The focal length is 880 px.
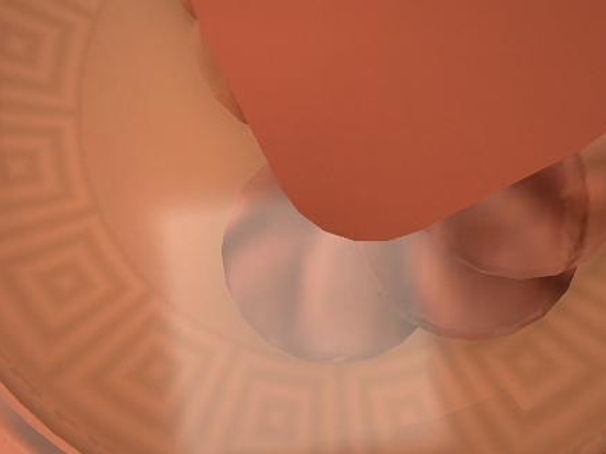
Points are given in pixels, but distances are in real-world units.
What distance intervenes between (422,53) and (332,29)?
10mm

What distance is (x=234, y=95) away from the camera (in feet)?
0.32

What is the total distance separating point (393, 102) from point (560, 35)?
0.064 ft

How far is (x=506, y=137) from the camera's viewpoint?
0.10 m

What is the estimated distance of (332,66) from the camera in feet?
0.32

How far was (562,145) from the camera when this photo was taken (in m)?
0.10

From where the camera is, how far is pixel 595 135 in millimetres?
97

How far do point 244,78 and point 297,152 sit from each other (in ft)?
0.03

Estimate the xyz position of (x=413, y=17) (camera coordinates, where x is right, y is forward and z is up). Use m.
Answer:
(0.012, 0.098, 0.023)

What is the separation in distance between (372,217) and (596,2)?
0.03 m

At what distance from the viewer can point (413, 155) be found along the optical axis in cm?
9.7

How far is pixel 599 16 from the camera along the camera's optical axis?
0.322 ft

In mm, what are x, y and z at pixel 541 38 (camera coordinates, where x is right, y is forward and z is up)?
(26, 98, 21)

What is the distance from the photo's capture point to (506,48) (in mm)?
98

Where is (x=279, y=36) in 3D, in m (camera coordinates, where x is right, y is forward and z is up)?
(-0.003, 0.098, 0.021)

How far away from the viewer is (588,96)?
9.7cm
